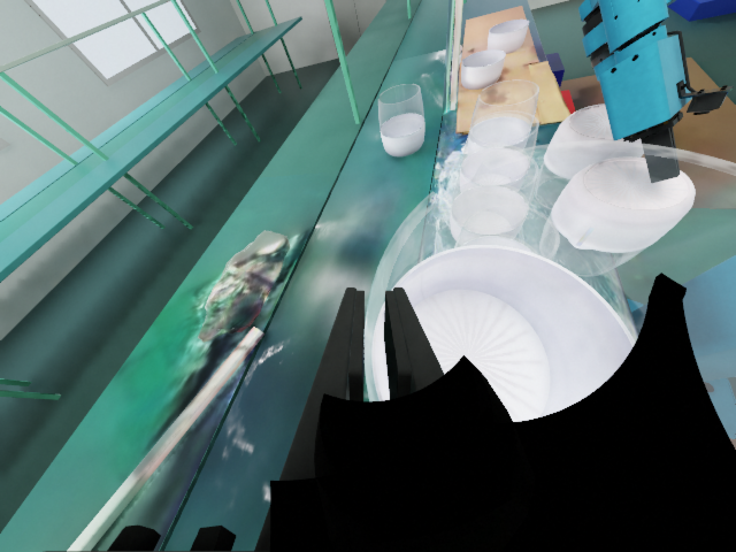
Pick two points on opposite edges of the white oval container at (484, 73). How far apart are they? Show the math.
True span ≈ 15.8 cm
Edges: (461, 69), (502, 69)
Span in pixels = 502 − 461 = 41 px
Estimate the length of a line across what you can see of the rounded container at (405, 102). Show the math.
True span ≈ 15.3 cm
Edges: (379, 120), (424, 120)
Span in pixels = 424 − 379 = 45 px
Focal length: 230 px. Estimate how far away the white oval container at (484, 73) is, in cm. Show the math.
Distance = focal length × true span / span in pixels = 230 × 15.8 / 41 = 88.6 cm
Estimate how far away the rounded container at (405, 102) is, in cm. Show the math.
Distance = focal length × true span / span in pixels = 230 × 15.3 / 45 = 78.2 cm
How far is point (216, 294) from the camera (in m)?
0.665
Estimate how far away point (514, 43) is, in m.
1.046
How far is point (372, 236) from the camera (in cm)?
69.0
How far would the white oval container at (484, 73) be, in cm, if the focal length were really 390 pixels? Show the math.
Distance = focal length × true span / span in pixels = 390 × 15.8 / 41 = 150.3 cm
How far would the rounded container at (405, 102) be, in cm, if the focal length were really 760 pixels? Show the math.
Distance = focal length × true span / span in pixels = 760 × 15.3 / 45 = 258.4 cm
